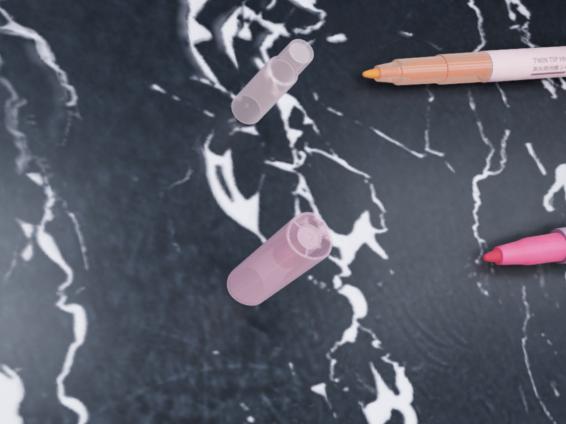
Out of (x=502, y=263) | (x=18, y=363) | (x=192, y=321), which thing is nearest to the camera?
(x=18, y=363)

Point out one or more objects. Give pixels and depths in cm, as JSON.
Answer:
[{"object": "orange pen", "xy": [533, 62], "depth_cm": 41.5}, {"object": "translucent pink cap", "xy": [281, 75], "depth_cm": 34.8}]

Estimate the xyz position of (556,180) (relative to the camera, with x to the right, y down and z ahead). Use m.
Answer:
(0.086, -0.010, 0.414)

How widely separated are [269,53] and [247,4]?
0.02 m

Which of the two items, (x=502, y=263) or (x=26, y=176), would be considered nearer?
(x=26, y=176)

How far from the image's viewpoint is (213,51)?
37.6cm

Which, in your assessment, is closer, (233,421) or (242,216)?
(233,421)

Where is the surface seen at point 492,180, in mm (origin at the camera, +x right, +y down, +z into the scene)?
(64, -10, 403)

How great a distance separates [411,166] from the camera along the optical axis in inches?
15.41

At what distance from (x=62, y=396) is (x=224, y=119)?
94 mm

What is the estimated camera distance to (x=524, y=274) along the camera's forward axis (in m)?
0.40

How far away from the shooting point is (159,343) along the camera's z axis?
0.34 meters

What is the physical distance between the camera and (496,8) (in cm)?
43.1

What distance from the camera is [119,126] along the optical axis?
35.4 centimetres

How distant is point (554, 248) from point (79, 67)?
0.15 meters

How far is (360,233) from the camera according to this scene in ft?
1.23

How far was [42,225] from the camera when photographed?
13.14 inches
